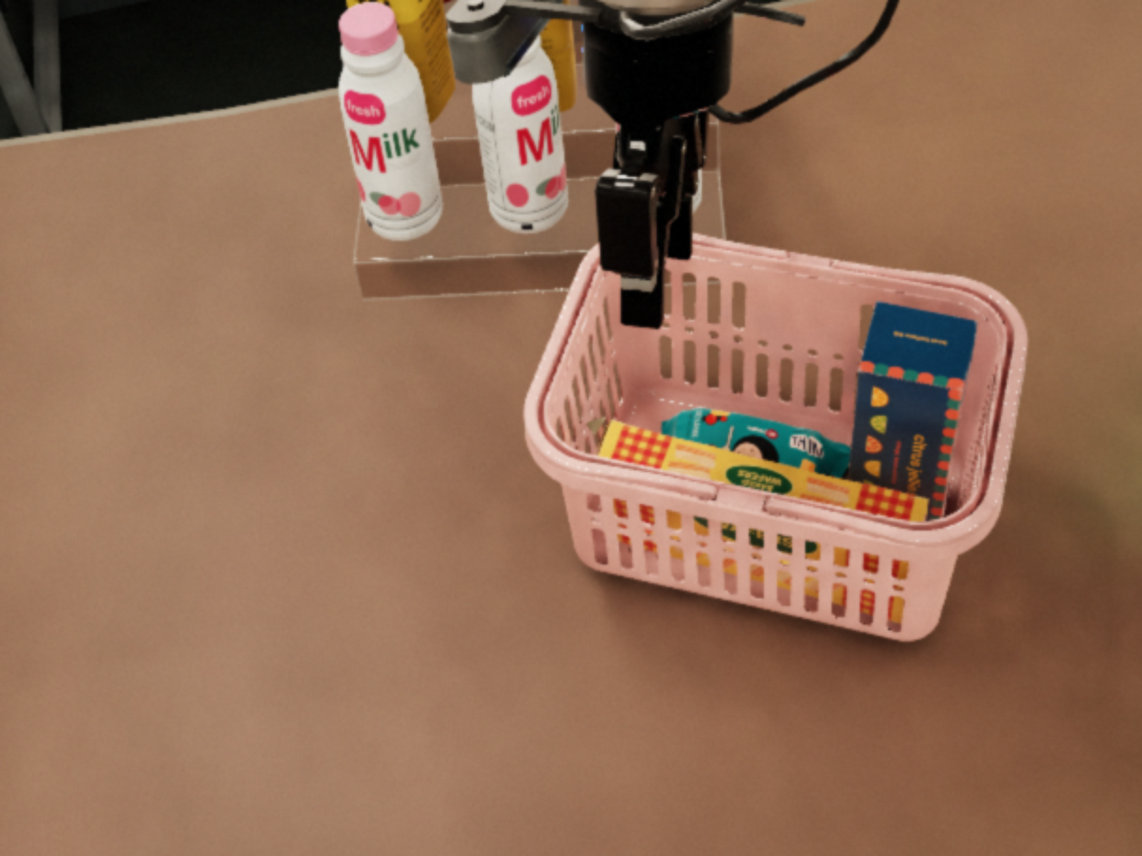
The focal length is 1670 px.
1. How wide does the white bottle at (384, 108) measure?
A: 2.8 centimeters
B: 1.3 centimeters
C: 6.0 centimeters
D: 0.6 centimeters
C: 6.0 centimeters
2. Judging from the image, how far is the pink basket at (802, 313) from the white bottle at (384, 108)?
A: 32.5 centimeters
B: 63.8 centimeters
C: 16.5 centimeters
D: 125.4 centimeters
A: 32.5 centimeters
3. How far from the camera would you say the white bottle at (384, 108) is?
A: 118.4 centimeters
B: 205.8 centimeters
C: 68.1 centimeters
A: 118.4 centimeters
